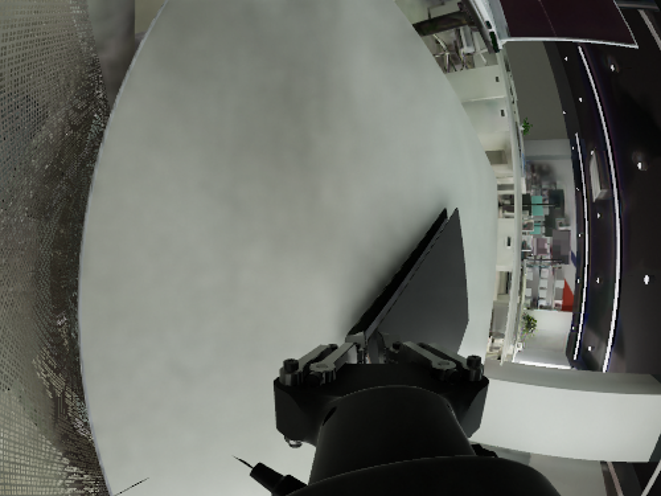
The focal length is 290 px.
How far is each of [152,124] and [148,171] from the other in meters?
0.024

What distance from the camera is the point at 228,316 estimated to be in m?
0.156

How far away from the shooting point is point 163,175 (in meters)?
0.124

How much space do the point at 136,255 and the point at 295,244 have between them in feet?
0.346

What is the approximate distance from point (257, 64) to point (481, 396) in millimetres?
223

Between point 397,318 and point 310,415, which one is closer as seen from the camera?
point 310,415

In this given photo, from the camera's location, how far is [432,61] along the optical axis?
17.56 inches

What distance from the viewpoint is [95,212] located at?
0.325 ft

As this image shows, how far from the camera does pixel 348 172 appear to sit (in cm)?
24.2

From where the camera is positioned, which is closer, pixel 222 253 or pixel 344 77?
pixel 222 253

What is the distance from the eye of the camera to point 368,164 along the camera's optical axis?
26.6cm

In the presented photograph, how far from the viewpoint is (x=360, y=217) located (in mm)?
257

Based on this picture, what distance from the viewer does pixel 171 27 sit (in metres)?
0.113

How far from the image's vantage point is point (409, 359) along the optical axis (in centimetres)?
13.6

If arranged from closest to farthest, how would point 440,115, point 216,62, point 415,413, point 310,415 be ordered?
point 415,413 < point 310,415 < point 216,62 < point 440,115

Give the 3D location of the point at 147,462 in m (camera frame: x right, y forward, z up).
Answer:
(-0.101, 0.107, -0.119)

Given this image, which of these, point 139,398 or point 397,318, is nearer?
point 139,398

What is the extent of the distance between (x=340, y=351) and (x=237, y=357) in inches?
2.67

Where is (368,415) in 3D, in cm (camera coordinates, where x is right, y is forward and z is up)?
(1.0, 6.8, -4.5)

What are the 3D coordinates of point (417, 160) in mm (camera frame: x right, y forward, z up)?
(114, 359, 115)

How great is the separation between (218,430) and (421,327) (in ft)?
0.741

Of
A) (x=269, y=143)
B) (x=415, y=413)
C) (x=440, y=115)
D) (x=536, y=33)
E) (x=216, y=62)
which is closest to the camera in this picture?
(x=415, y=413)
